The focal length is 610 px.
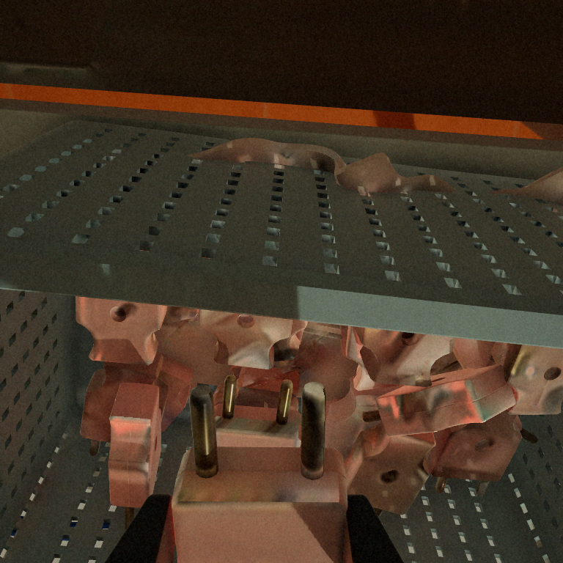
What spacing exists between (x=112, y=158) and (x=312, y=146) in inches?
2.71

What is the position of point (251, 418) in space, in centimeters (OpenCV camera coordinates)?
(-1.1, 5.0, 22.2)

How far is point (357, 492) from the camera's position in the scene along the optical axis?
0.25 m

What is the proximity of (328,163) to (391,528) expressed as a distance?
170 millimetres

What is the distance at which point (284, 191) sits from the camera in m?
0.19

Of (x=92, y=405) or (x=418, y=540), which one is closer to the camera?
(x=92, y=405)

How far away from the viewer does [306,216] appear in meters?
0.17

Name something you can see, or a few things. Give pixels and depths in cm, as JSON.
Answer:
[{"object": "pink plug", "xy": [215, 507], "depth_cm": 10.6}]

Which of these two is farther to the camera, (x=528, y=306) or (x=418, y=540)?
(x=418, y=540)

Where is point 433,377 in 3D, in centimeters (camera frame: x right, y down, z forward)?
(5.9, 3.8, 23.8)

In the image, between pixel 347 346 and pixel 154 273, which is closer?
pixel 154 273

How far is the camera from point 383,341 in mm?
208

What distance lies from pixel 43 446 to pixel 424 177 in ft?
0.67

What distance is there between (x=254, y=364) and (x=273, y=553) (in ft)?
0.36

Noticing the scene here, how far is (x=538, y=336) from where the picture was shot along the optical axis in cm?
12.7

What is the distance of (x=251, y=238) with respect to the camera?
0.15 meters

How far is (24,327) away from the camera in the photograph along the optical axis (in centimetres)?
23.8

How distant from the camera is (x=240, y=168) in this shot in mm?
208
